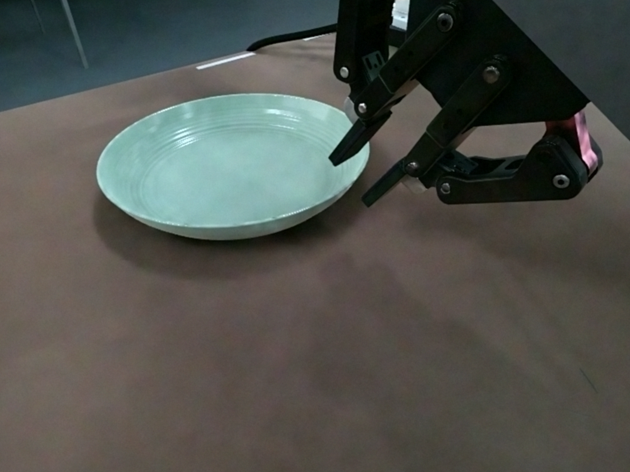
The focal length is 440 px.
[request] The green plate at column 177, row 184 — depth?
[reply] Around 32.9 cm.
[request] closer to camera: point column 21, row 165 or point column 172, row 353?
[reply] Point column 172, row 353.
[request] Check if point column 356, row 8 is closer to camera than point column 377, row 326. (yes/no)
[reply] Yes.
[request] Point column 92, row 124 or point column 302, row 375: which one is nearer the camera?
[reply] Point column 302, row 375.
